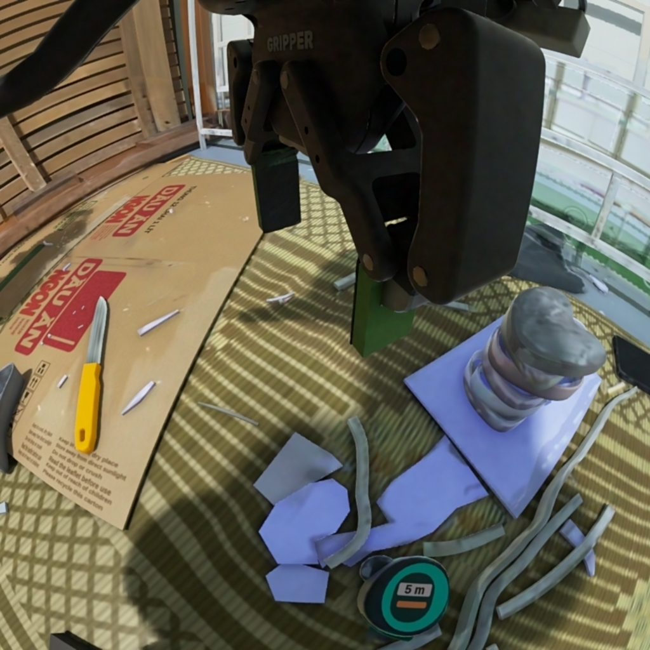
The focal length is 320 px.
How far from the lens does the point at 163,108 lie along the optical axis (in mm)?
736

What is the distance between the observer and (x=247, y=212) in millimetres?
507

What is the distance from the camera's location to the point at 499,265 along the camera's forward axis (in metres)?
0.065

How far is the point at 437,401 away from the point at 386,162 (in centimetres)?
24.5

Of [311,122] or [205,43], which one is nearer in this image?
[311,122]

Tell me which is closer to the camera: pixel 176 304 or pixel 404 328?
pixel 404 328

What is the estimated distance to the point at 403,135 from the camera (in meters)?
0.083

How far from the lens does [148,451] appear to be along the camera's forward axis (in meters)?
0.239

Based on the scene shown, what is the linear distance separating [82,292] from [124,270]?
7.4cm

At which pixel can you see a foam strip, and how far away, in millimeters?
(568,510), 196 millimeters

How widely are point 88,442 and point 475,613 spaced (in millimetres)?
347

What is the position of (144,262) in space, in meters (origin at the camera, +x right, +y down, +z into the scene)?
(-0.267, -0.093, 0.420)

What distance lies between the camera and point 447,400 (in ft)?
0.907

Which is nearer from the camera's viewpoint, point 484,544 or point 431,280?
point 431,280

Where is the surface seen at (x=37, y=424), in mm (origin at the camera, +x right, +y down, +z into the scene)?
(-314, 108, 240)

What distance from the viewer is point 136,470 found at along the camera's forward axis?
22.6cm

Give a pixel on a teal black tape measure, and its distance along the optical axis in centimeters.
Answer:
(397, 584), 15.5 centimeters

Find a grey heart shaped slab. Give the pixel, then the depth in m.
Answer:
(545, 347), 0.186 m

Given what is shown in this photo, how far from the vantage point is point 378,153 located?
7.5 centimetres

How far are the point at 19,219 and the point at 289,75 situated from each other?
0.862 metres
